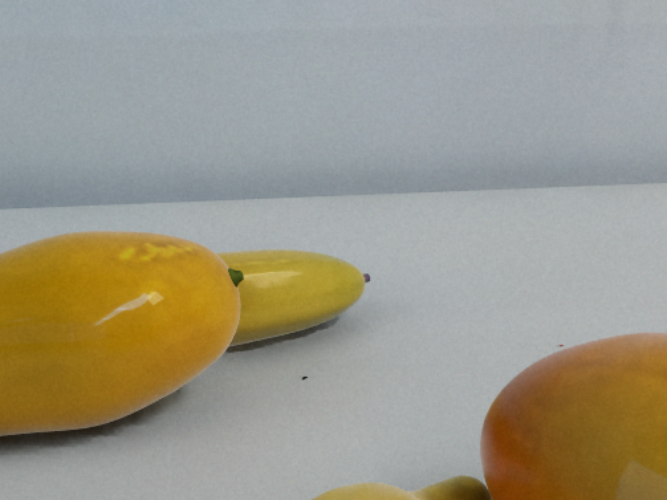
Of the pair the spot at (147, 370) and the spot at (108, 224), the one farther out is the spot at (108, 224).
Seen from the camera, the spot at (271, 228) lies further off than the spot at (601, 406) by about 36.2 centimetres.
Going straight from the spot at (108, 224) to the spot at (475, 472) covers 34.0 centimetres.
